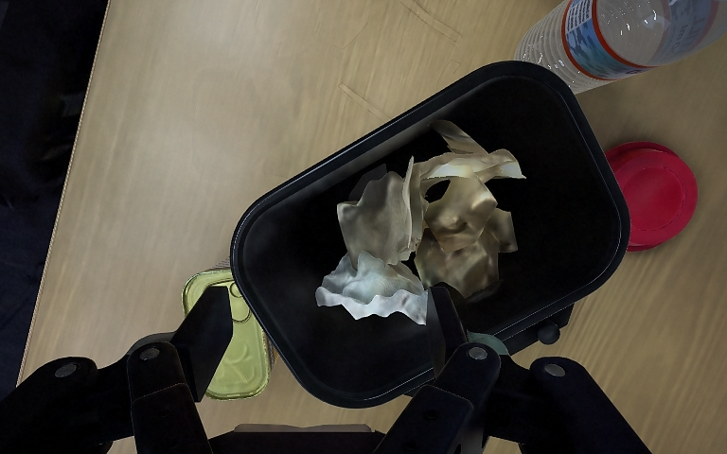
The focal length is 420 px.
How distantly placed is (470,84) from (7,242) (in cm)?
150.9

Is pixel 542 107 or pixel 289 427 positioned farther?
pixel 542 107

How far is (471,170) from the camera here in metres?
0.225

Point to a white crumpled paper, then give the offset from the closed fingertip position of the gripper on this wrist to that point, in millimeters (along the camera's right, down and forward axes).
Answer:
(392, 287), offset (31, 8, 84)

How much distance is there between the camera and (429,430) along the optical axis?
0.265 feet

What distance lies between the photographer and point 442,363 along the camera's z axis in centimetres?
12.3

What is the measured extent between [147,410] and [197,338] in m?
0.040

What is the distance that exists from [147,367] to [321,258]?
10.39 inches

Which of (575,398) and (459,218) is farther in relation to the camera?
(459,218)

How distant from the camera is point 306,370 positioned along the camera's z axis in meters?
0.222

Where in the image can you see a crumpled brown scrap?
[368, 212]

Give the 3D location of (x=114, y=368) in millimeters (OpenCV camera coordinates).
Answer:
(-68, 38, 113)

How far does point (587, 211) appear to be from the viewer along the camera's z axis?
0.232 m

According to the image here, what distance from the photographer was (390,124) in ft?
0.653

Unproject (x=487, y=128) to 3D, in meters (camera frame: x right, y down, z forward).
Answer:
(0.092, -0.073, 0.307)

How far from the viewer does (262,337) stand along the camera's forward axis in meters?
0.307

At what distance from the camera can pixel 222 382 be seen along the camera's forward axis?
31.2 centimetres

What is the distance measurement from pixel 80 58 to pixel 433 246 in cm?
130.1

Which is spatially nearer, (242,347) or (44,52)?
(242,347)
